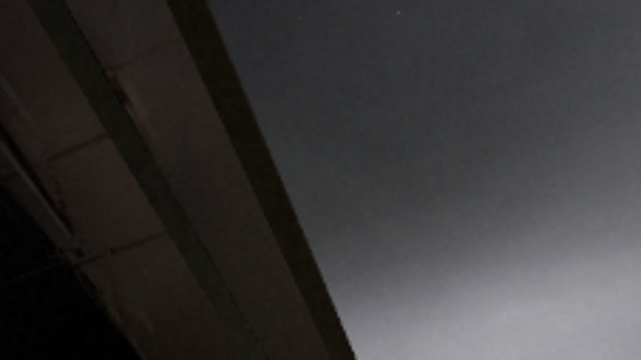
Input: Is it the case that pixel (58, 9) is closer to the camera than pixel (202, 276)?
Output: yes
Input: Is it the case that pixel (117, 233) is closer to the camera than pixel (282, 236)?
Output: no
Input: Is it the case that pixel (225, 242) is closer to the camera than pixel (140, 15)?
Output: no
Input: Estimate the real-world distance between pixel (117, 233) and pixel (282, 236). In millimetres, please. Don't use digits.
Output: two hundred fifty-three millimetres
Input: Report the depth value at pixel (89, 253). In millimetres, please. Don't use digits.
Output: seven hundred three millimetres
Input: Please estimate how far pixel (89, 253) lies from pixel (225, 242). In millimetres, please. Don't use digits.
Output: two hundred five millimetres
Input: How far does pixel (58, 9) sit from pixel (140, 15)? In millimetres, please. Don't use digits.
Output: ninety-two millimetres
